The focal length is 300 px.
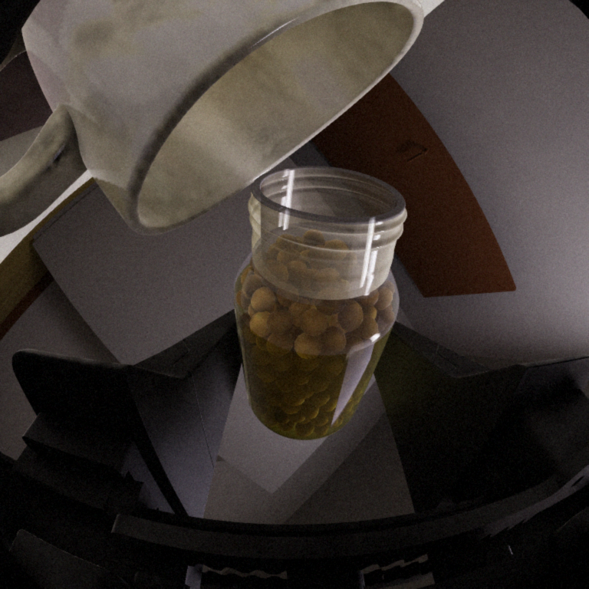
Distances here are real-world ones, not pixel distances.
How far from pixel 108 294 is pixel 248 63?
4.869 ft

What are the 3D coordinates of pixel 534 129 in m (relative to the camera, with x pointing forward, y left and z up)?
(0.879, -1.086, 0.749)

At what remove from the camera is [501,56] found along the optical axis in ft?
2.46

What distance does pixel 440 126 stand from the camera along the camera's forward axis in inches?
49.43

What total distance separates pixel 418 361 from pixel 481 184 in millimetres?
1699

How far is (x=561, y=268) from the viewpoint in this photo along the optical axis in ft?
3.91

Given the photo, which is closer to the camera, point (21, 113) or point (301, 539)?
point (301, 539)

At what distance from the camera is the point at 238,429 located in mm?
1477

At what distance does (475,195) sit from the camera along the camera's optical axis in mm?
1389

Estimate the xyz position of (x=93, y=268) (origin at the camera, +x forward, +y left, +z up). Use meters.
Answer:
(1.229, 0.997, 0.131)

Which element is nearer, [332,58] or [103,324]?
[332,58]

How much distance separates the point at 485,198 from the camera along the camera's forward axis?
1.35m

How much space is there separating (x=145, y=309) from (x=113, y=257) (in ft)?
1.03

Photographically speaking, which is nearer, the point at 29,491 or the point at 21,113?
the point at 29,491

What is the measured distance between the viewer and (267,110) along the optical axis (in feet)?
0.28

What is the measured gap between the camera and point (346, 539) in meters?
0.03

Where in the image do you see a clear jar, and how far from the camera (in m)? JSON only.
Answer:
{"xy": [304, 333], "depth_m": 0.064}

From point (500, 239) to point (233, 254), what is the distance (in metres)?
1.55
